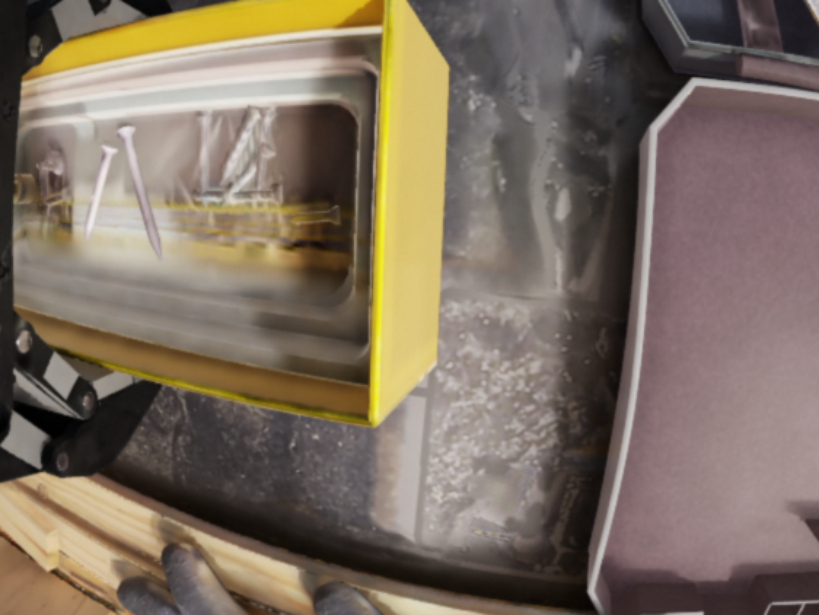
Laterally, the brownish-grey flat strip near (757, 15) lies away from the gripper tips by 8.0 inches to the right.
In the gripper frame, the vertical correction needed to align with the brownish-grey flat strip near (757, 15) is 2.7 inches up.
